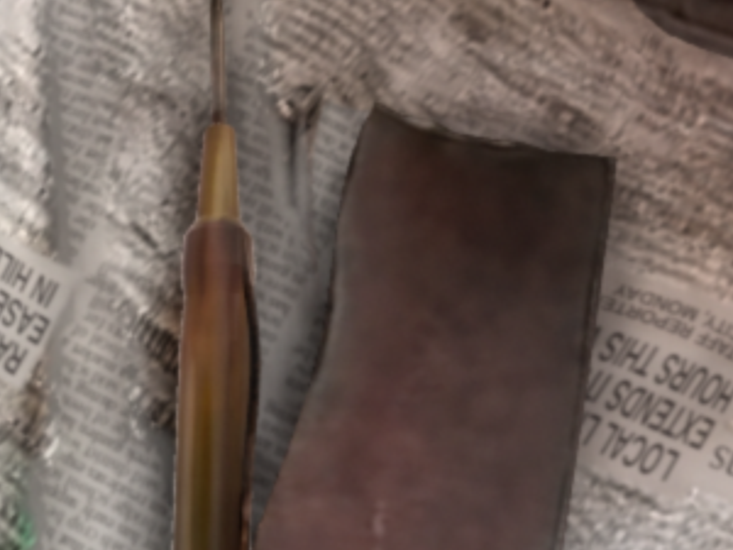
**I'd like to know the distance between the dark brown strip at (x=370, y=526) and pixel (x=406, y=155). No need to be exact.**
roughly 0.07 meters

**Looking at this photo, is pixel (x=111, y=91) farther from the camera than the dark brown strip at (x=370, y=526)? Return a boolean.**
True

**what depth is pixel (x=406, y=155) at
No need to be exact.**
The camera is 0.17 meters from pixel (x=406, y=155).

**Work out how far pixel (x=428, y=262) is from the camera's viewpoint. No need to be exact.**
I'd say 0.16 meters.

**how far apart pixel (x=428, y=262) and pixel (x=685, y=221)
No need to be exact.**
0.06 meters or so.

